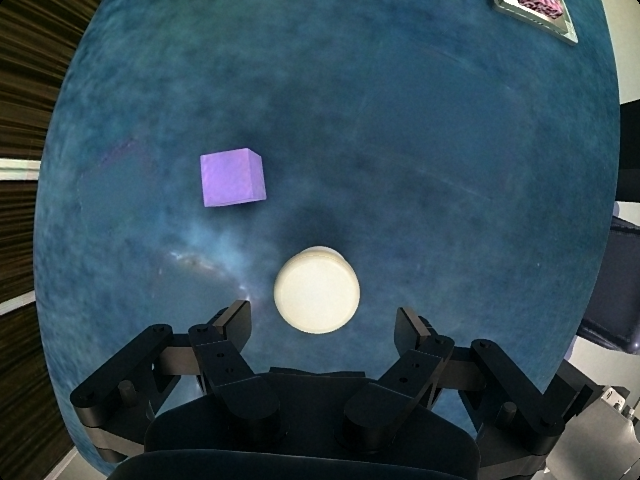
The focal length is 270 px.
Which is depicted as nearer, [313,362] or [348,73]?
[348,73]

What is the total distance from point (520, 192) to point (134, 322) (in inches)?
15.75

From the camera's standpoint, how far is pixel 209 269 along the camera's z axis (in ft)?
0.72

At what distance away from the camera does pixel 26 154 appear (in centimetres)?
35.0

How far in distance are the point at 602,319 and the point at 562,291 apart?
25.3cm

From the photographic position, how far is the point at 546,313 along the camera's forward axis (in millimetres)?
213

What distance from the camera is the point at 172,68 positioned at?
197 millimetres

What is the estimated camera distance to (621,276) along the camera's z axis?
258 millimetres

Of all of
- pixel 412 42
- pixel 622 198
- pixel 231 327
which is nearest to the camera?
pixel 231 327

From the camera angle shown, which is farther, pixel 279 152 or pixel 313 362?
pixel 313 362

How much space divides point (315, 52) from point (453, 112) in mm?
126

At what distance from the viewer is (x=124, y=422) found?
0.05 meters

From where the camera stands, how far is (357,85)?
0.19 meters

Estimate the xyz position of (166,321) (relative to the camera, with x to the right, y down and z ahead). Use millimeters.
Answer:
(-150, 80, 231)

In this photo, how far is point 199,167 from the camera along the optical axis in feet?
0.69

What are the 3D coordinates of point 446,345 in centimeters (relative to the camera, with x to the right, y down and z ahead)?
(4.9, 4.1, 9.3)

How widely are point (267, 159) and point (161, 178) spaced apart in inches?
3.95
